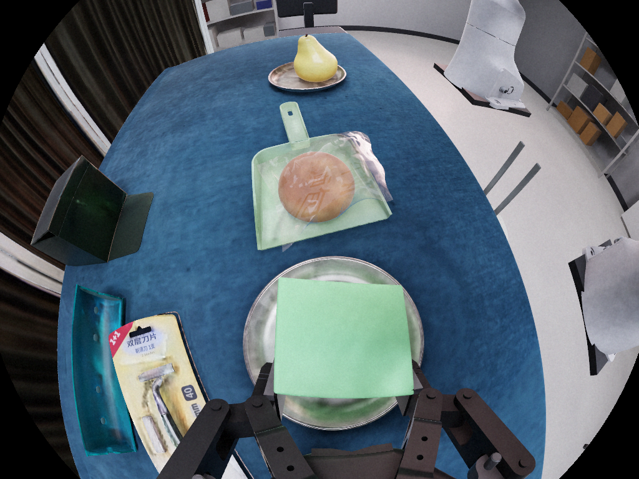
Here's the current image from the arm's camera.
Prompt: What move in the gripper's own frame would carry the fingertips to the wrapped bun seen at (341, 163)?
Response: Right 0.6 centimetres, up 13.3 centimetres, forward 8.3 centimetres.

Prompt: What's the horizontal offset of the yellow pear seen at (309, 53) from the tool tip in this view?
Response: Left 2.9 centimetres.

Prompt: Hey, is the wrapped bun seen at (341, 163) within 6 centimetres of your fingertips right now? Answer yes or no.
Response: No.

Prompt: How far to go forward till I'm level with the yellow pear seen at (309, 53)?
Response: ~21.5 centimetres.

